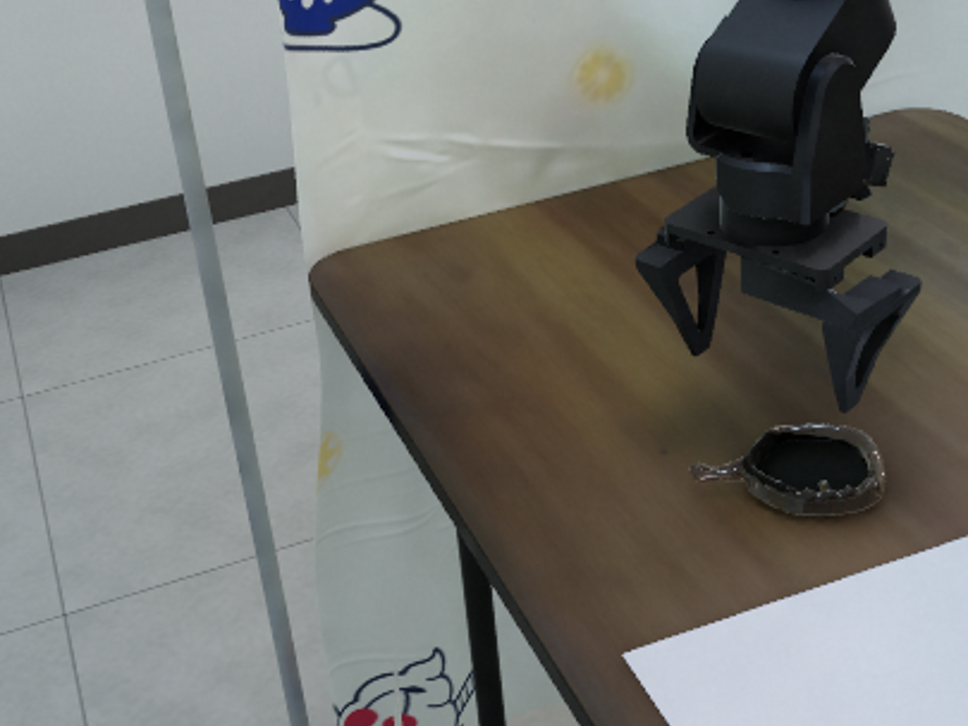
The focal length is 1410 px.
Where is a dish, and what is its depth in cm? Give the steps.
Pixel: (835, 454)
Edges: (688, 469), (883, 469)
Apparent size = 883 - 688 = 195 px
True size ≈ 10.7 cm
Distance = focal length × true size / apparent size = 1410 × 10.7 / 195 = 77.4 cm
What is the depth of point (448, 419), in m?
0.910
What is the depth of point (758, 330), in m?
0.965
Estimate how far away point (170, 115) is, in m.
1.123
